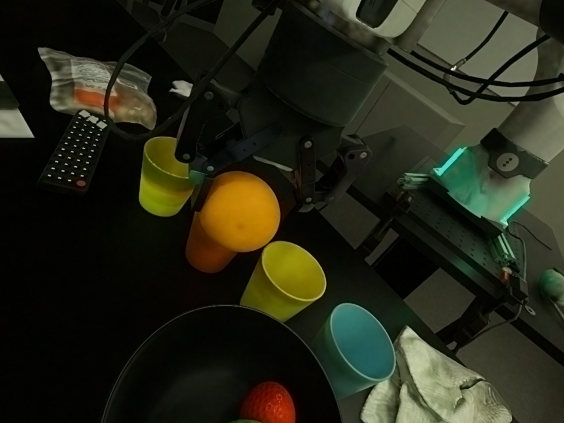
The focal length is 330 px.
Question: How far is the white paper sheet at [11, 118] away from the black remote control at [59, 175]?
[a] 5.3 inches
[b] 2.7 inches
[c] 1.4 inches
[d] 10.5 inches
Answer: [a]

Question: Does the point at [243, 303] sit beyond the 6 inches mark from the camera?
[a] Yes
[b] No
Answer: [a]

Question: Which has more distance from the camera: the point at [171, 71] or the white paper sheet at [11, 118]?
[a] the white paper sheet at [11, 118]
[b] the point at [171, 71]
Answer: [b]

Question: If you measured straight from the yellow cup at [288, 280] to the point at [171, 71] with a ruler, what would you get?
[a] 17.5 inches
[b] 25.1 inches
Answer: [b]

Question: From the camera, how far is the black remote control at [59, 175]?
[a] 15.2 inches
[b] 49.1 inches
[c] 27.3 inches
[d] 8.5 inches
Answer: [a]

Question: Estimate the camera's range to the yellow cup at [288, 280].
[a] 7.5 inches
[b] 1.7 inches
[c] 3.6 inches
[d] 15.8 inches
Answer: [d]

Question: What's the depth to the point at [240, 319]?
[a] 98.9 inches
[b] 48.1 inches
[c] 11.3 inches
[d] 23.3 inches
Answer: [c]

